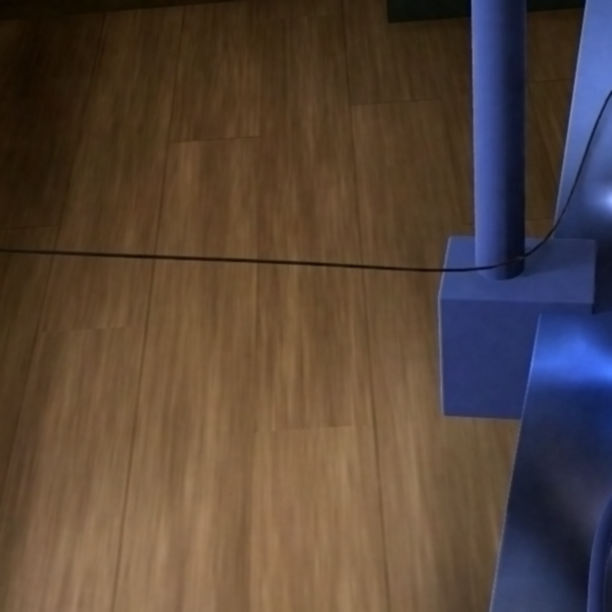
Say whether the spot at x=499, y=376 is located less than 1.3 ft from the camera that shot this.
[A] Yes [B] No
B
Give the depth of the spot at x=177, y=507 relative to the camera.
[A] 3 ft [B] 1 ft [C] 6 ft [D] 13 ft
C
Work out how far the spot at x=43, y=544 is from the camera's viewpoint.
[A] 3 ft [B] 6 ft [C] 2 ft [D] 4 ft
B
